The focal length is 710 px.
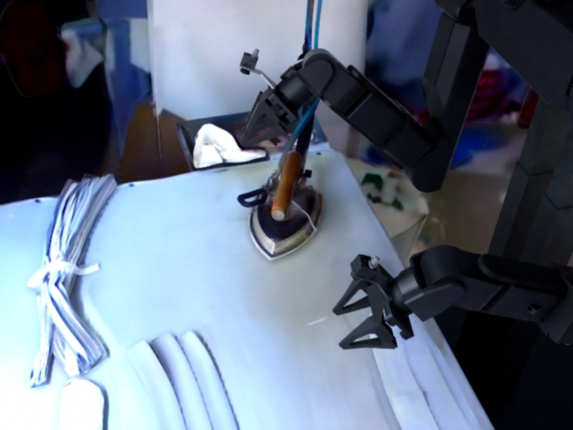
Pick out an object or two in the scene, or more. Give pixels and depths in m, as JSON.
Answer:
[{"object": "crumpled white cloth", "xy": [210, 140], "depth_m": 1.515}, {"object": "white fabric strip", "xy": [212, 399], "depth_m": 1.074}]

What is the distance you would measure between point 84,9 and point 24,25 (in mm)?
384

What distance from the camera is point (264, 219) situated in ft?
4.324

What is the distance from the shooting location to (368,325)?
98.6 cm

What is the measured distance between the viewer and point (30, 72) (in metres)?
1.993

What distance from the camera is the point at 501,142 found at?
2816 millimetres

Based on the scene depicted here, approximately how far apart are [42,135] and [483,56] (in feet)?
4.716

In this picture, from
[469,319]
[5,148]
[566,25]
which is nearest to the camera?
[566,25]

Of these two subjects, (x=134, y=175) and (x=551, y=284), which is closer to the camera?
(x=551, y=284)

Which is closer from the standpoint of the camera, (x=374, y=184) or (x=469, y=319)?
(x=469, y=319)

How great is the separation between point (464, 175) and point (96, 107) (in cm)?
135.2

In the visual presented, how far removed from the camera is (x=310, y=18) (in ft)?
4.506

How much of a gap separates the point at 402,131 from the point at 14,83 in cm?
132.9

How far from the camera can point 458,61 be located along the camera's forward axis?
1226mm

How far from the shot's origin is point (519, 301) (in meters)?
1.019

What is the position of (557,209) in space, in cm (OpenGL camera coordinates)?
(47.5, 1.0, -124.2)

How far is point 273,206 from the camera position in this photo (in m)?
1.236

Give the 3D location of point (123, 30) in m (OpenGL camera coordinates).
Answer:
(-0.457, 0.516, -1.989)
